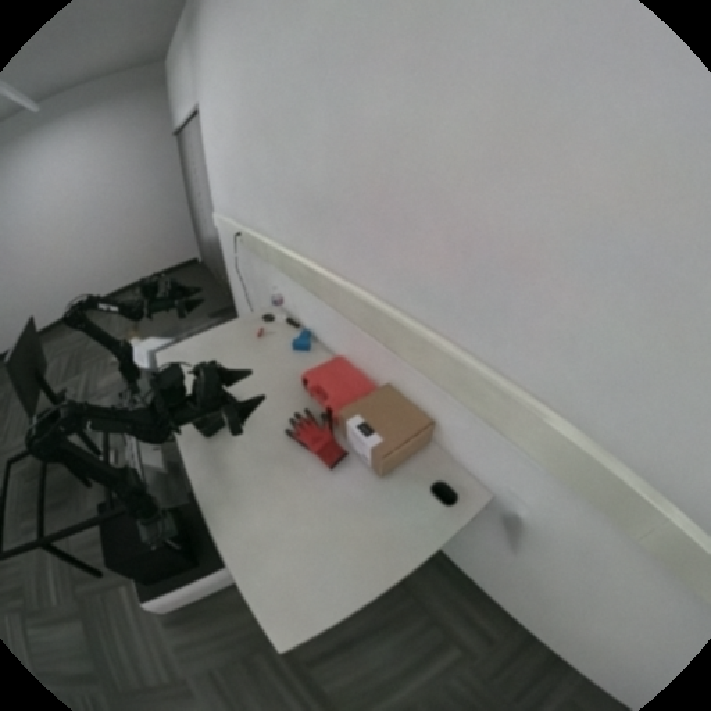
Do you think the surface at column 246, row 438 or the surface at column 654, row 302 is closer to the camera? surface at column 654, row 302
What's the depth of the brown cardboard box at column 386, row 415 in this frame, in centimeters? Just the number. 99.6
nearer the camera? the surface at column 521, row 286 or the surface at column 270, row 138 surface at column 521, row 286
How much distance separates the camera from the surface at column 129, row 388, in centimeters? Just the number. 98.0
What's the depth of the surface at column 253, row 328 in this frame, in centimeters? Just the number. 161.5
